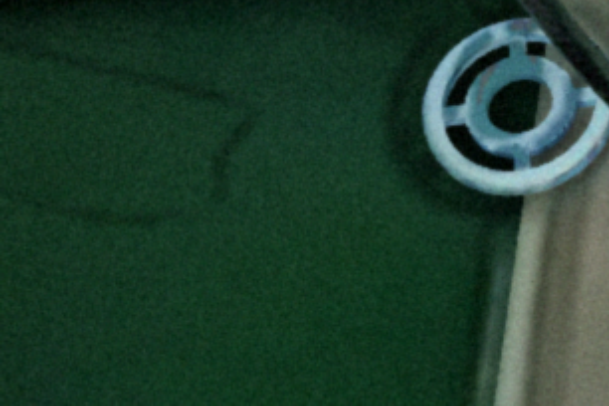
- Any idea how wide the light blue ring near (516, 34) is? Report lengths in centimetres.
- about 4.1 cm
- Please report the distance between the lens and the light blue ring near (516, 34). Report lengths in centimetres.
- about 67.4 cm
